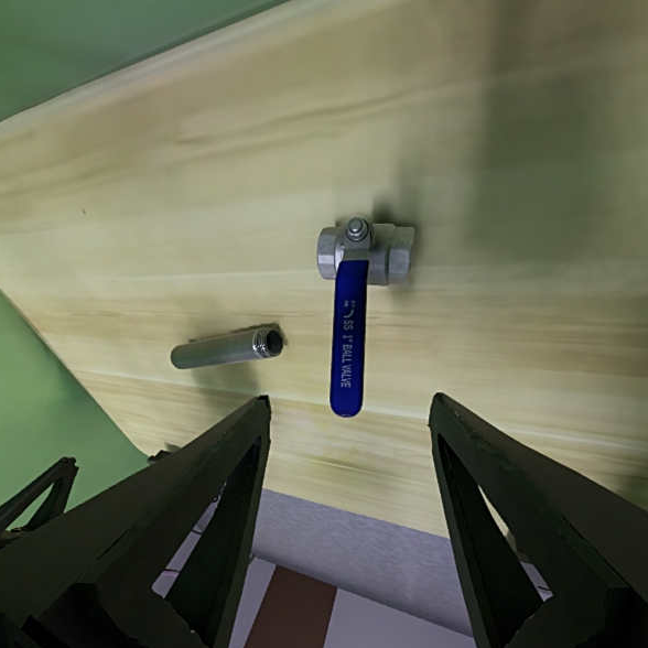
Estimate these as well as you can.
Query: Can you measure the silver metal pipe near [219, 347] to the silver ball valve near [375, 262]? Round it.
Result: Around 20 centimeters
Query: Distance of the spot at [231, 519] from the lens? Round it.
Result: Around 8 centimeters
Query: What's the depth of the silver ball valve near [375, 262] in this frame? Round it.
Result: Around 17 centimeters
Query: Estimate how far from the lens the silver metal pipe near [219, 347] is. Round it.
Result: Around 30 centimeters
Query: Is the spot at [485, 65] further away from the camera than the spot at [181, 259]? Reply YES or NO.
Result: NO
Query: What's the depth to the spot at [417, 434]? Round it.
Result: Around 30 centimeters
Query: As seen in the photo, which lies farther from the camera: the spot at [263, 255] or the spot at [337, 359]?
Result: The spot at [263, 255]
